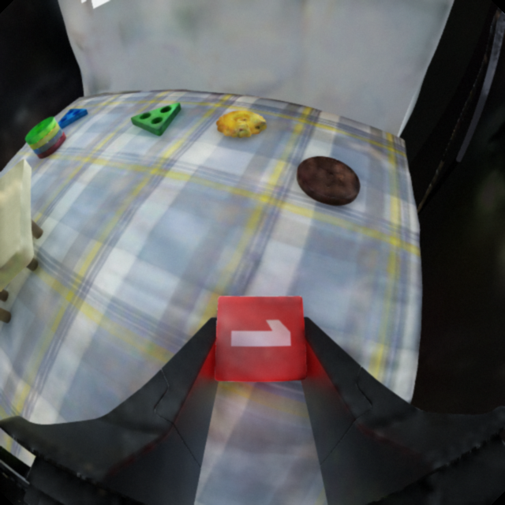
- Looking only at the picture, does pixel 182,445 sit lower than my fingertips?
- Yes.
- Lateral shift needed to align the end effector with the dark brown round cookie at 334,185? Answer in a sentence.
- The left-right offset of the dark brown round cookie at 334,185 with respect to the end effector is 2.1 inches to the right.
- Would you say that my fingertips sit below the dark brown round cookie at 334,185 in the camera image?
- Yes.
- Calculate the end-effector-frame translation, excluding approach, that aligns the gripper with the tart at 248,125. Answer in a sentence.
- To center the tart at 248,125 on the tool axis, the gripper moves 0.2 inches to the left and 3.5 inches up.
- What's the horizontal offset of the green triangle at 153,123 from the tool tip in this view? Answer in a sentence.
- Seen from the wrist camera, the green triangle at 153,123 is offset from the fingertips by 3.8 inches to the left.
